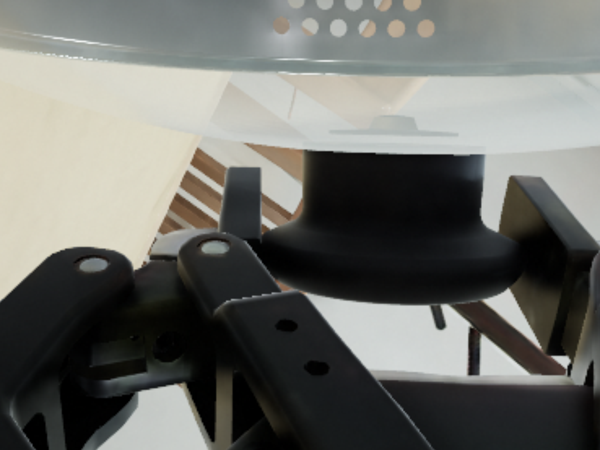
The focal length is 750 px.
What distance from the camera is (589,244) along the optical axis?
0.132 m

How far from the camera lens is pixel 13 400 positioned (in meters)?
0.085

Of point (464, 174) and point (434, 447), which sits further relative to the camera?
point (464, 174)

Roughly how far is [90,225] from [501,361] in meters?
1.222

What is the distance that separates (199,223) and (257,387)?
33.70 inches

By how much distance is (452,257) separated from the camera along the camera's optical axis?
131mm

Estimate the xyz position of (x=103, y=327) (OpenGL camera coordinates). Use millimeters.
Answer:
(-29, -15, -110)

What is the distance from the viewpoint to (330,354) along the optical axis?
0.087 metres

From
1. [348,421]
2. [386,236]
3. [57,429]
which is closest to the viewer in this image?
[348,421]

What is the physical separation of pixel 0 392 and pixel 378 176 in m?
0.076

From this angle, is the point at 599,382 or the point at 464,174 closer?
the point at 599,382

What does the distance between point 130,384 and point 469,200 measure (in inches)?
2.76

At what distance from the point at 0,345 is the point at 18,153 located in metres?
0.311

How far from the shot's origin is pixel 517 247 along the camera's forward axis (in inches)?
5.72

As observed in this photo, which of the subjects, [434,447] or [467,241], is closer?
[434,447]

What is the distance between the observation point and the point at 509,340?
1.154m

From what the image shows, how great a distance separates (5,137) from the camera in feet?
1.179

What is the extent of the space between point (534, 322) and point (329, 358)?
72 millimetres

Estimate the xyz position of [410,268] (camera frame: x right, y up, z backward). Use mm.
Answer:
(19, -7, -128)

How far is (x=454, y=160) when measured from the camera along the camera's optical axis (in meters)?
0.137

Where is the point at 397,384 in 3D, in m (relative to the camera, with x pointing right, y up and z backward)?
(0.012, -0.020, -0.094)

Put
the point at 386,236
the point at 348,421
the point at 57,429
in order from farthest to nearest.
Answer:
the point at 386,236 > the point at 57,429 > the point at 348,421

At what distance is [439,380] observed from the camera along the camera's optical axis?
9.6 centimetres
